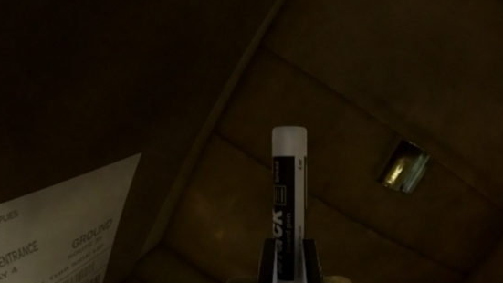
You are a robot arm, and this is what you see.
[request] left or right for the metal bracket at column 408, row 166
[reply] right
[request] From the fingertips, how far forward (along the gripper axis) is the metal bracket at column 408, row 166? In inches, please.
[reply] 3.4
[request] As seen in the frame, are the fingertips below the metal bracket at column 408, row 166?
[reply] yes
